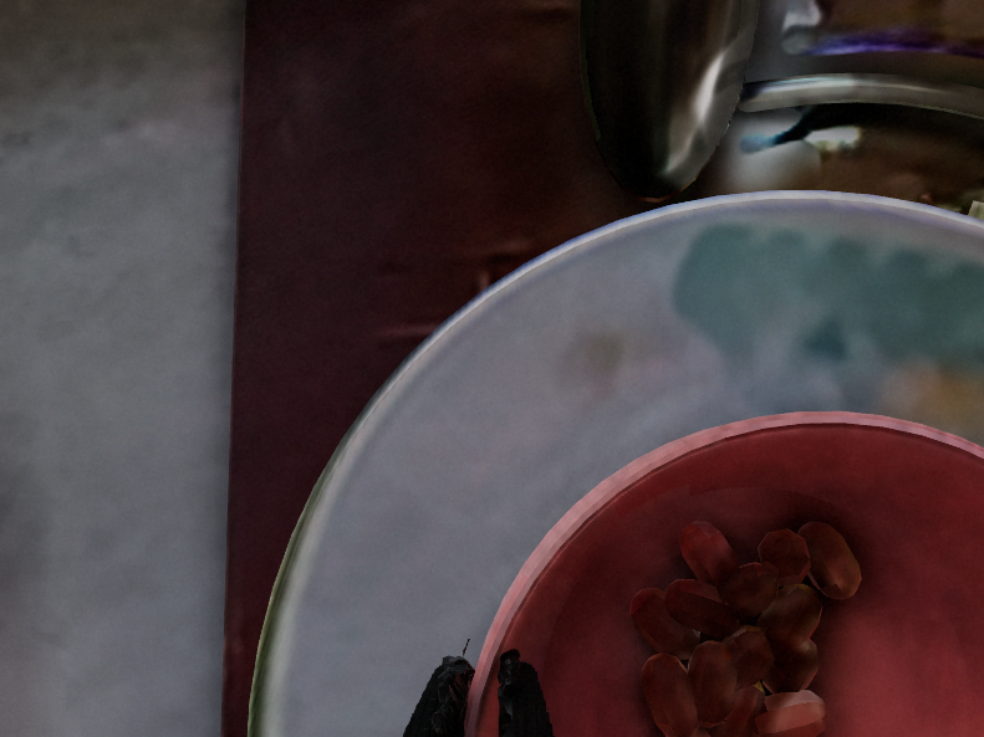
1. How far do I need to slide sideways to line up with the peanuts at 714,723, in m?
Right by 0.04 m
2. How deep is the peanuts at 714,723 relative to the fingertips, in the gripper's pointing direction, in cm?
1 cm
